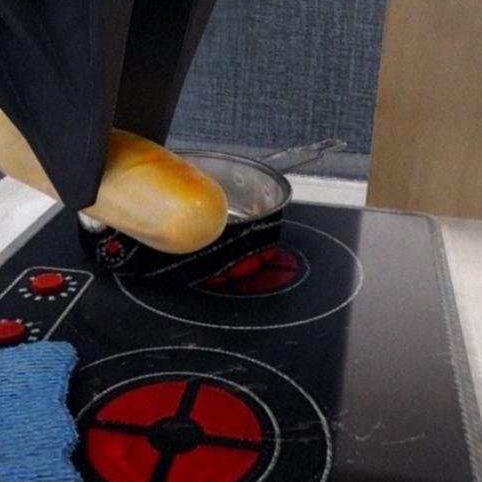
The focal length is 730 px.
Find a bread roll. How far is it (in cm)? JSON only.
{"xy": [185, 194], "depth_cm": 22.1}
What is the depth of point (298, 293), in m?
0.30
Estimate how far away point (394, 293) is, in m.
0.30
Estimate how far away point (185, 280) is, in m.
0.29
